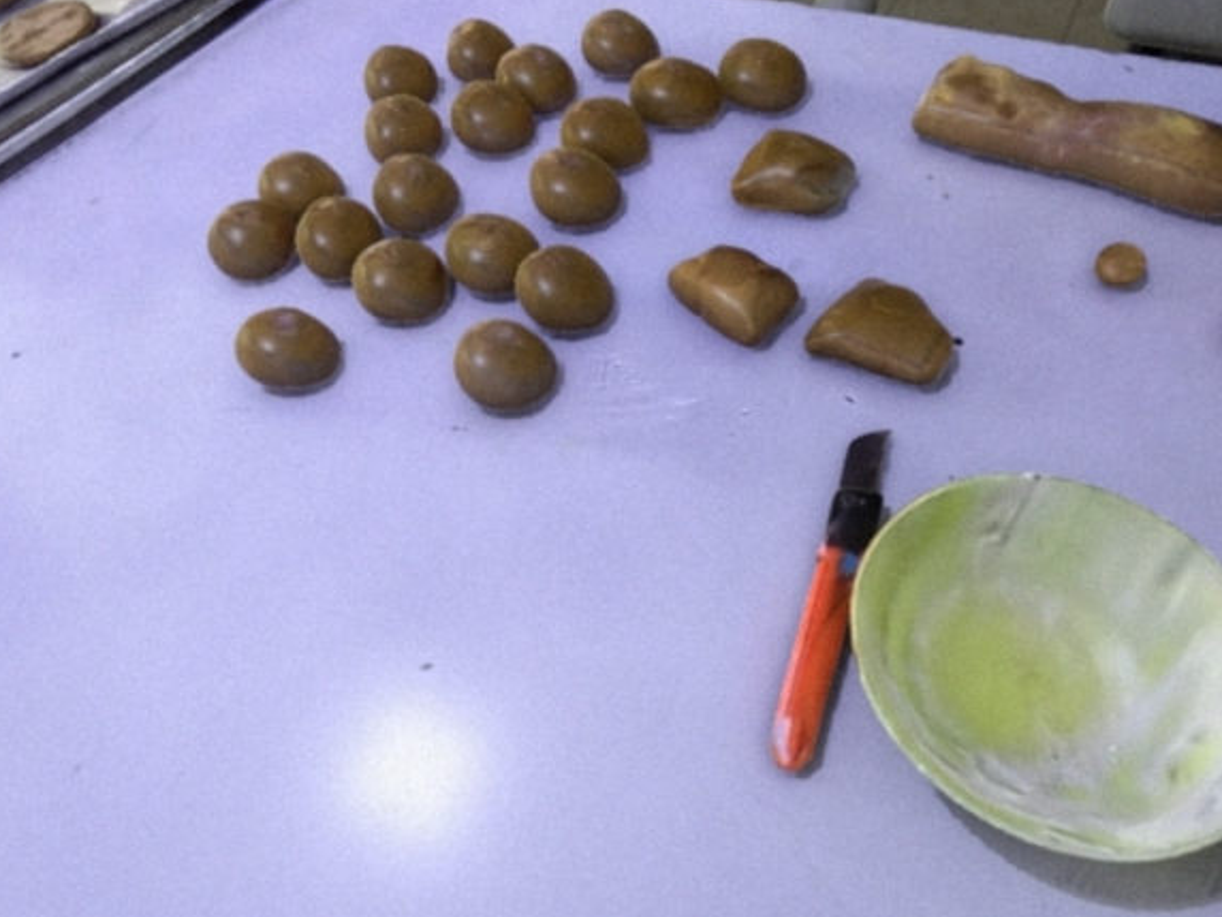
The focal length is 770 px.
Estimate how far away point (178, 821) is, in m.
0.37
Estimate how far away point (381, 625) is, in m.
0.41
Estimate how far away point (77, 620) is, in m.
0.43
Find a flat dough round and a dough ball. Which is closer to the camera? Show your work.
Flat dough round: pixel (48, 20), depth ≈ 70.2 cm
Dough ball: pixel (505, 381), depth ≈ 44.8 cm
Compare the depths: 44.8 < 70.2
Closer: dough ball
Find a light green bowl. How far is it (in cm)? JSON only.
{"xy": [1103, 610], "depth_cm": 35.2}
